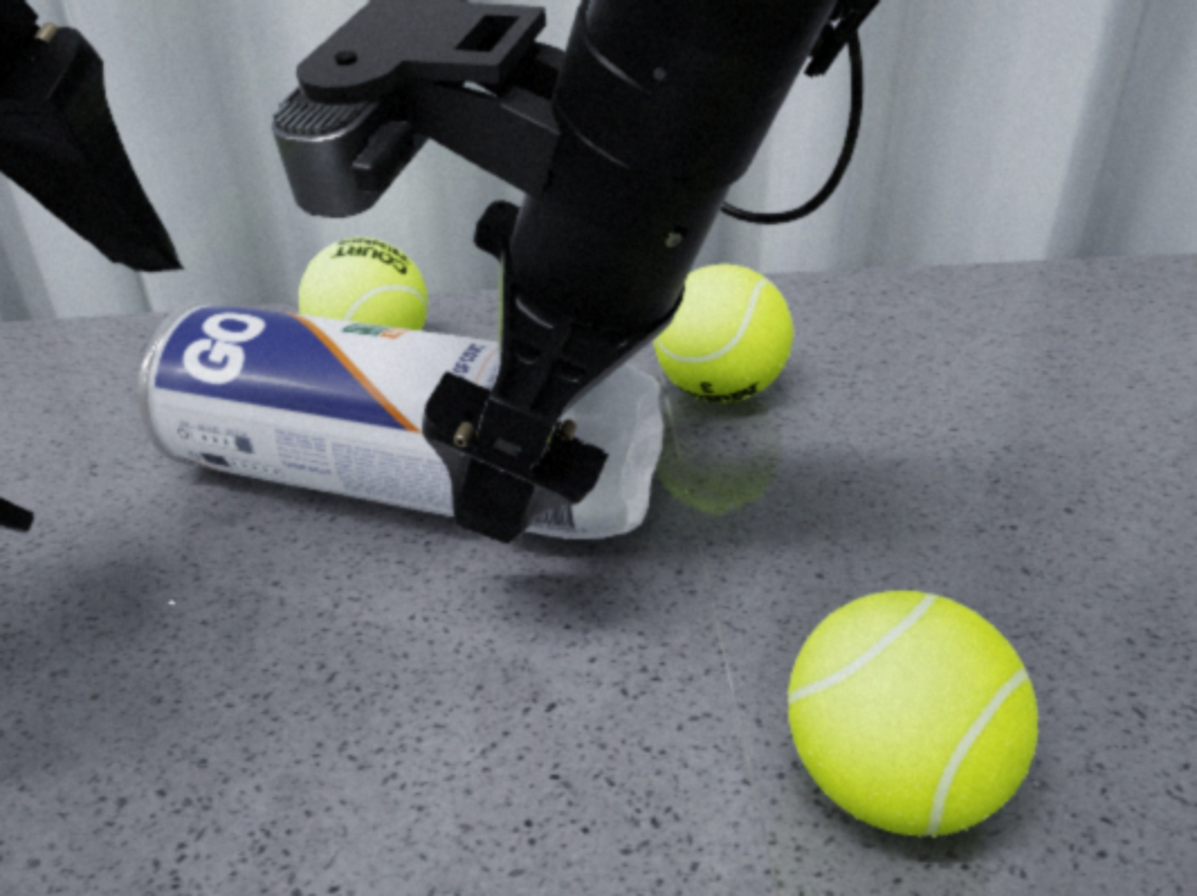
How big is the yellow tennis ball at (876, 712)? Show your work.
Real size: about 6.4 cm
Endpoints: (788, 712), (1036, 712)
Apparent size = 1036 - 788 = 248 px
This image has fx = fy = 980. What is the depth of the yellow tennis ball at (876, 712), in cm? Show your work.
Depth = focal length * real size / apparent size = 980 * 6.4 / 248 = 25.3 cm
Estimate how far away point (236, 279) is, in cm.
60.9
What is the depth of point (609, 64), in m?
0.240
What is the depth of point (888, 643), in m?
0.258
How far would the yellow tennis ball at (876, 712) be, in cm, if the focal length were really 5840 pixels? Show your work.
Depth = focal length * real size / apparent size = 5840 * 6.4 / 248 = 150.7 cm
